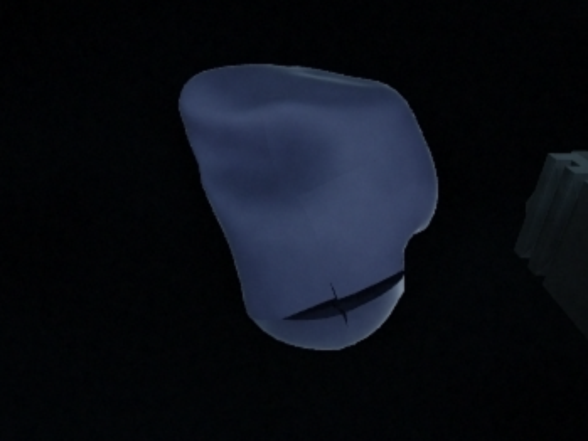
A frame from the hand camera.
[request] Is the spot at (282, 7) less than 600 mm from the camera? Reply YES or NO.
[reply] YES
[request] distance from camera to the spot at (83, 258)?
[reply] 258 mm
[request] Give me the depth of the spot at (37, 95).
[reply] 270 mm
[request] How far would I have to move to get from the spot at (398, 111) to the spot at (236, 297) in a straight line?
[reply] 134 mm
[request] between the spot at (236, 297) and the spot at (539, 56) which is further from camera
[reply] the spot at (539, 56)
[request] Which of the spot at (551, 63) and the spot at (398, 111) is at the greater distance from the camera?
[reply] the spot at (551, 63)
